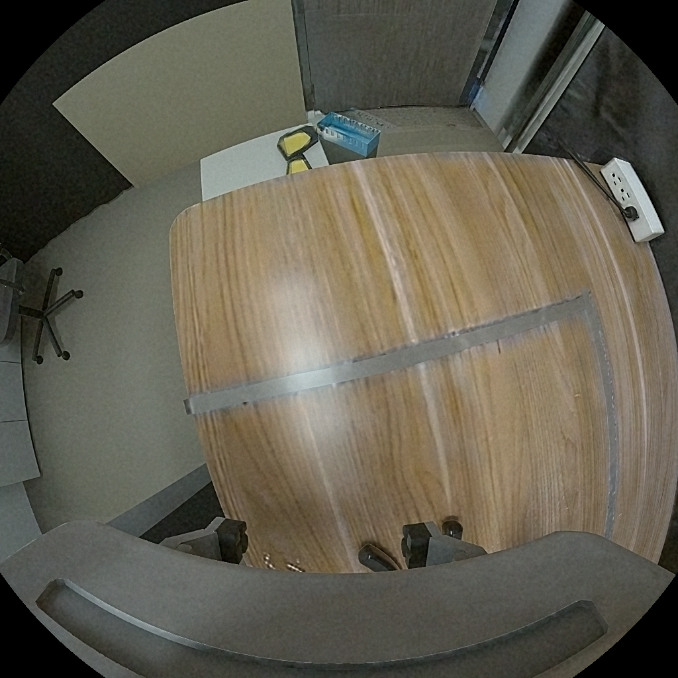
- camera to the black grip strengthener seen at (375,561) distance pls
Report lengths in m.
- Around 0.199 meters
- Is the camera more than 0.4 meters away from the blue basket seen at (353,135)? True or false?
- True
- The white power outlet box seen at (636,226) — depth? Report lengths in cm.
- Around 24.4 centimeters
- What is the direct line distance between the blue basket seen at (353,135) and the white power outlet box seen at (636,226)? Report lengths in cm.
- Around 98.2 centimeters
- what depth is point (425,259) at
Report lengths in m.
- Around 0.256 meters
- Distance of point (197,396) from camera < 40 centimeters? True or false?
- True
